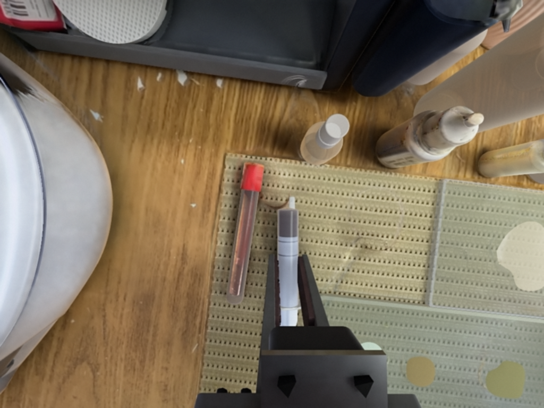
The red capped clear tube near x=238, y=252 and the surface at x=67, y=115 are 13.6 cm apart.
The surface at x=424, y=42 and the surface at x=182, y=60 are 14.0 cm apart.
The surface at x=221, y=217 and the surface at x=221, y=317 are 7.9 cm apart.
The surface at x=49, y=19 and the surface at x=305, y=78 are 16.7 cm apart.
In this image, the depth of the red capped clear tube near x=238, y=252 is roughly 17.7 cm.
